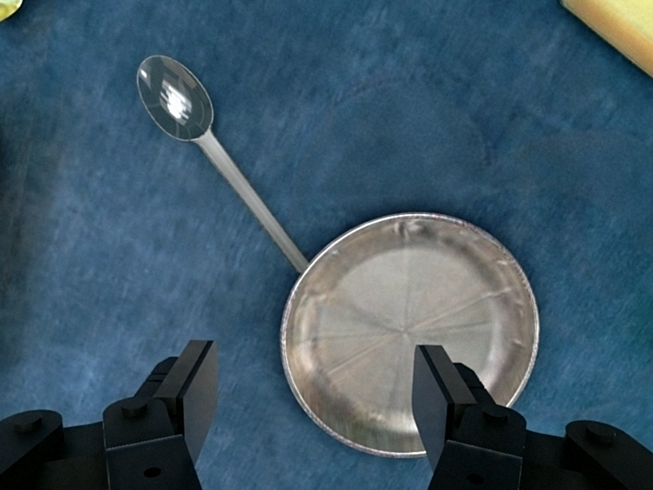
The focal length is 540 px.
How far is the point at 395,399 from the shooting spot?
31.0 cm

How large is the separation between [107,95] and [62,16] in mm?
42

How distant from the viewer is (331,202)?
28.8 centimetres

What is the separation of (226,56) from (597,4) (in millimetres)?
175

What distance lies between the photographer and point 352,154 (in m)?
0.284

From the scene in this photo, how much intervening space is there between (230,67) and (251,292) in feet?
0.389

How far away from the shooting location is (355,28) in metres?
0.271

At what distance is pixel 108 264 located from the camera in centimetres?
29.1

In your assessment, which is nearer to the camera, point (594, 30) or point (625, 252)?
point (594, 30)

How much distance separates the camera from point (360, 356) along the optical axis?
1.000 feet

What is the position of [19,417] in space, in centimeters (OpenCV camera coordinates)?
(-5.8, 3.3, 10.1)

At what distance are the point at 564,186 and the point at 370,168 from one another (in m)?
0.104

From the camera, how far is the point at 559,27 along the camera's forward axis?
0.274 m

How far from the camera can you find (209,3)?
10.53 inches

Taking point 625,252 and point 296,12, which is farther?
point 625,252

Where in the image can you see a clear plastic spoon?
[169, 85]

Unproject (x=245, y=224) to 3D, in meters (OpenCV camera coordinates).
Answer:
(-0.043, -0.011, 0.289)

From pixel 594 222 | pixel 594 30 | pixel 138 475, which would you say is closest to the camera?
pixel 138 475
